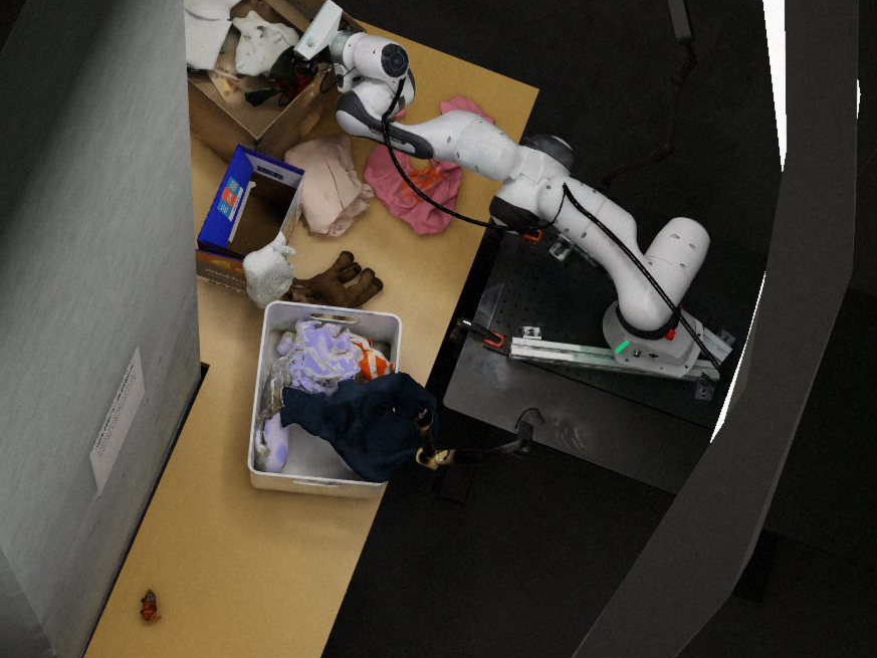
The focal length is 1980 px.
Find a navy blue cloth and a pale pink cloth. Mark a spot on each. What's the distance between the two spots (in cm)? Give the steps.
Navy blue cloth: at (368, 426), depth: about 410.5 cm
Pale pink cloth: at (343, 189), depth: about 440.1 cm
Difference in the image plane: about 51.5 cm
Depth difference = 440.1 - 410.5 = 29.6 cm
Distance = sqrt(difference in the image plane^2 + depth difference^2) = sqrt(51.5^2 + 29.6^2) = 59.4 cm
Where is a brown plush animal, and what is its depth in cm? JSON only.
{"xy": [336, 290], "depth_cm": 433.7}
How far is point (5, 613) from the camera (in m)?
3.331
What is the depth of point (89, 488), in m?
3.417
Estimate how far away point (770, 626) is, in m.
5.038
